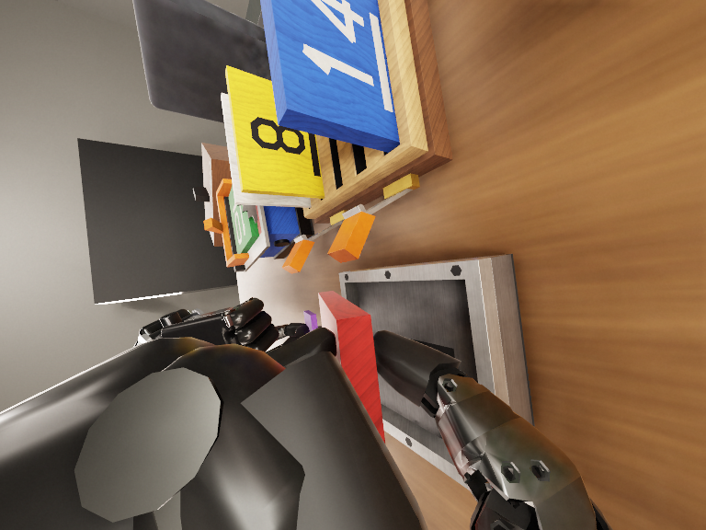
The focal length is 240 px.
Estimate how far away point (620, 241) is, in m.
0.113
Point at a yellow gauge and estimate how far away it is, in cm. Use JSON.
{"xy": [296, 173], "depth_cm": 23.8}
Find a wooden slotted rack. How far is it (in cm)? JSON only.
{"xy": [358, 181], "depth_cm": 20.5}
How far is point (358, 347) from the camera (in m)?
0.080
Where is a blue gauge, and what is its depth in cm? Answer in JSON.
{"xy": [344, 93], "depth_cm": 14.2}
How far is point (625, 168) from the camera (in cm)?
11.0
